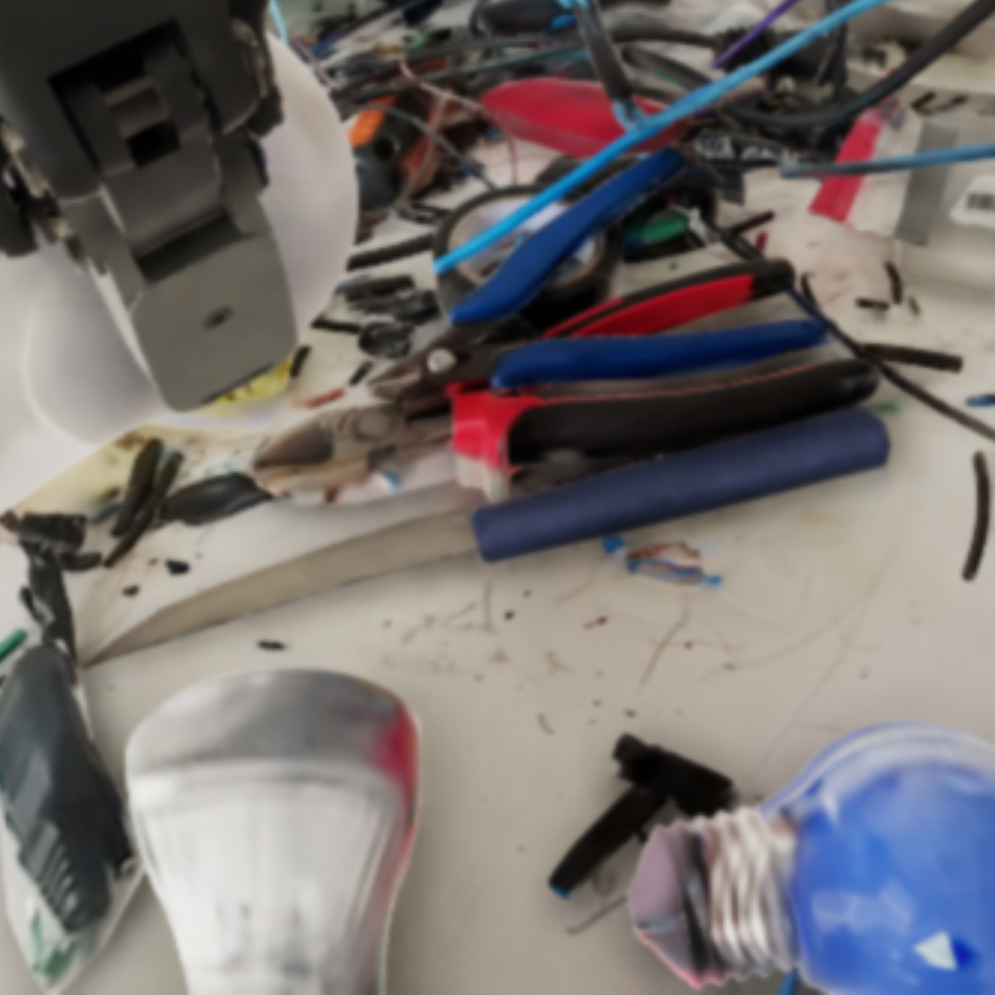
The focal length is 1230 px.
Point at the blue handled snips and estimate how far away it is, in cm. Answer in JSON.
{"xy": [485, 324], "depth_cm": 32.5}
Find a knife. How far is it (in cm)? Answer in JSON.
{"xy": [617, 506], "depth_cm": 29.0}
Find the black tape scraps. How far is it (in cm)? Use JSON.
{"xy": [718, 793], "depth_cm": 23.4}
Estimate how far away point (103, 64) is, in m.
0.113
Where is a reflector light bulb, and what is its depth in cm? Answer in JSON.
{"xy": [222, 772], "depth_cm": 20.1}
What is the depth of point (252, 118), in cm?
13.9
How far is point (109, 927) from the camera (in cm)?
23.3
